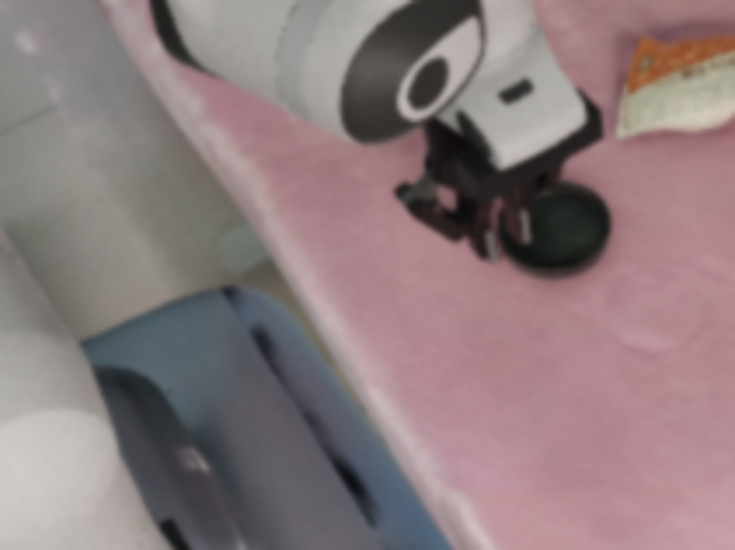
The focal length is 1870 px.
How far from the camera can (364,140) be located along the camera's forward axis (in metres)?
1.031

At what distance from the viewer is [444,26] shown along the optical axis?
1008 millimetres

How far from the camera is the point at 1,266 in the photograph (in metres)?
0.889

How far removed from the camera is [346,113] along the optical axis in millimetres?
1008

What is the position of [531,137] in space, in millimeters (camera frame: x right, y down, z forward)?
(96, -81, 1088)

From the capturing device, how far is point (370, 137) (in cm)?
102.7

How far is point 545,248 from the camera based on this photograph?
1.314 m

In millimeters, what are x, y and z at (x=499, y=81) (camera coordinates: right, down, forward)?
(78, -115, 1101)

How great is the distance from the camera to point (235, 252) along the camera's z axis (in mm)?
2288

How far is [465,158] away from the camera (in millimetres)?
1115

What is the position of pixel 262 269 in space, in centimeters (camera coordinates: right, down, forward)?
(-12.5, -0.7, 228.9)

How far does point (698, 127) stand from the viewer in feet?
4.434
